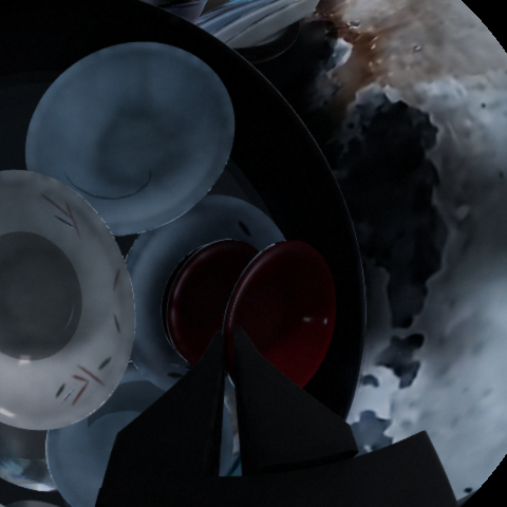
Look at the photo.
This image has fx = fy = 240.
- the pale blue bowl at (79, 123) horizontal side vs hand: left
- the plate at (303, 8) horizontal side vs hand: right
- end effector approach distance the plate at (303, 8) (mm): 156
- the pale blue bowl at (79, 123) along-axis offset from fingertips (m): 0.09
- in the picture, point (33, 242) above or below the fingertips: above
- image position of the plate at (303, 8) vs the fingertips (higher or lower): higher
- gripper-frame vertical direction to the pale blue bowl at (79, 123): up
